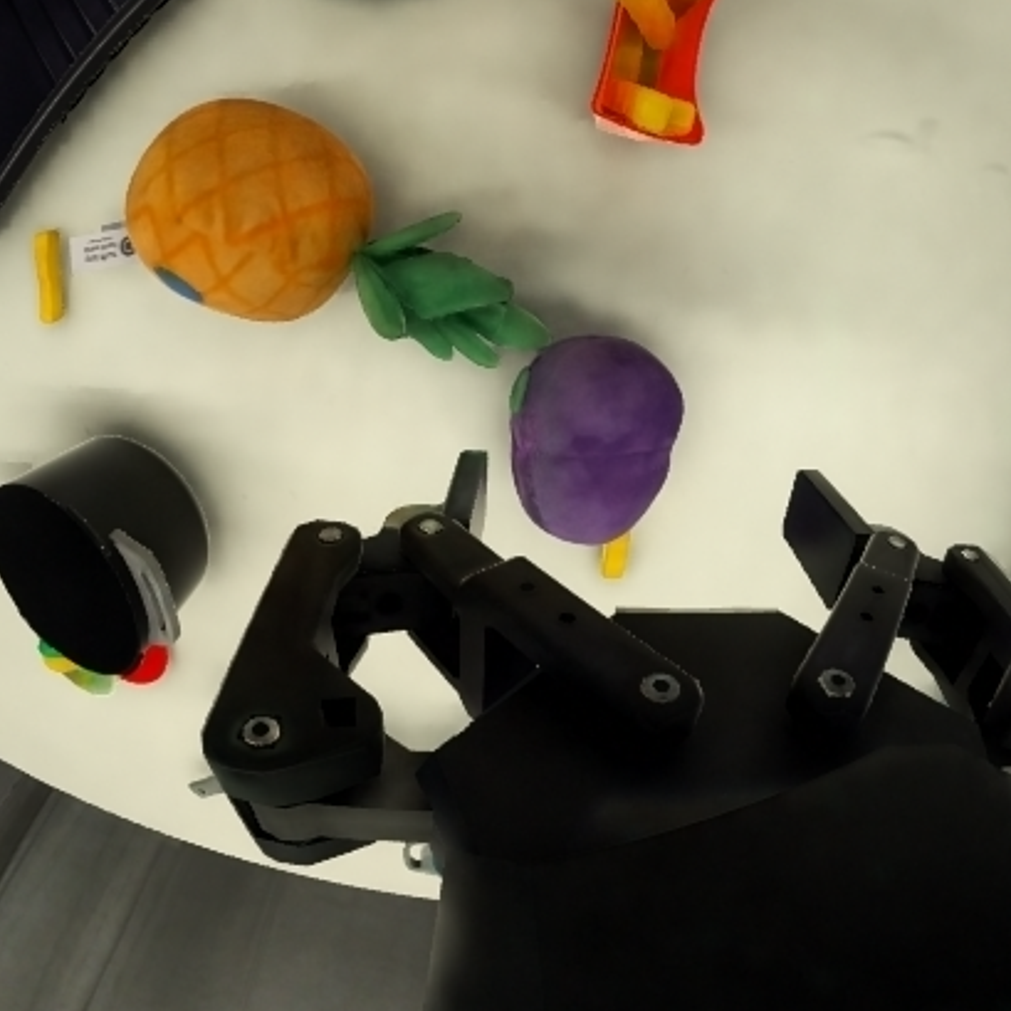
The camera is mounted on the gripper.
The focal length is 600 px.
the black saucepan z distance from camera - 29.6 centimeters
the purple plush eggplant located at (x=616, y=441) physical width - 6.5 centimeters
the purple plush eggplant located at (x=616, y=441) distance from the black baking tray located at (x=40, y=11) - 37.9 centimeters
